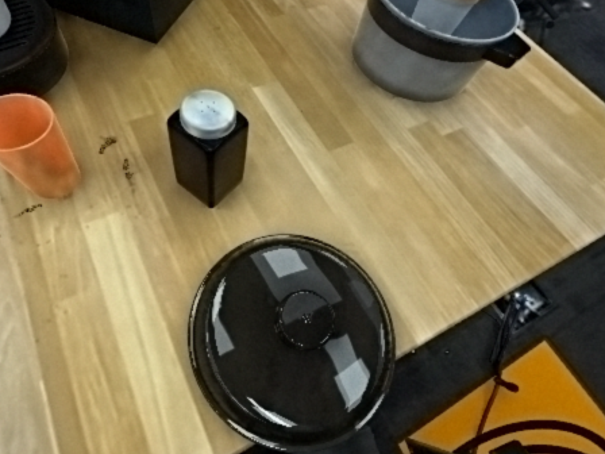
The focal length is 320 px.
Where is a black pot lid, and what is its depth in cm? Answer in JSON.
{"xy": [293, 351], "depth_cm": 17.2}
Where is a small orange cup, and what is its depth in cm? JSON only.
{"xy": [6, 130], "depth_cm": 19.0}
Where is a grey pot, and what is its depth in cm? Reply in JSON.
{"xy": [396, 47], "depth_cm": 26.5}
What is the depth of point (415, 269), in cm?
22.3
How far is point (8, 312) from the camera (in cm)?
18.1
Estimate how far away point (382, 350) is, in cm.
18.0
